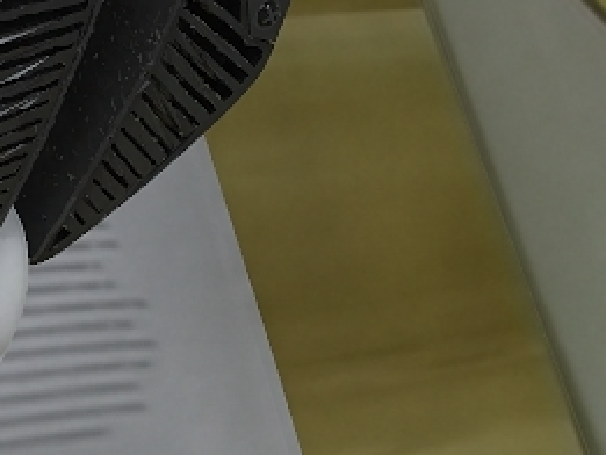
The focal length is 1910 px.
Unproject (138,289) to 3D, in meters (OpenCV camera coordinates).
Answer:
(-0.048, 0.018, 0.557)

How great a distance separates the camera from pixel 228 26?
316 millimetres

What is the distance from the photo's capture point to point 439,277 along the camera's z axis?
608 millimetres

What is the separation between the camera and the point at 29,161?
11.77 inches

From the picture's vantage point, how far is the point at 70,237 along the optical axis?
318 millimetres

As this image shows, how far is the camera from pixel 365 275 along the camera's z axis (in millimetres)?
596

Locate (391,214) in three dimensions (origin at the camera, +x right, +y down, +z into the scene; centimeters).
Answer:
(2.8, -0.4, 61.1)

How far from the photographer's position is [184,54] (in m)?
0.316

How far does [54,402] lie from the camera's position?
20.83 inches

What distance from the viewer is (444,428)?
584 mm

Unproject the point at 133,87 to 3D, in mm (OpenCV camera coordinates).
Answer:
(-27, -22, 304)

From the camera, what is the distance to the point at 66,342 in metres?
0.539
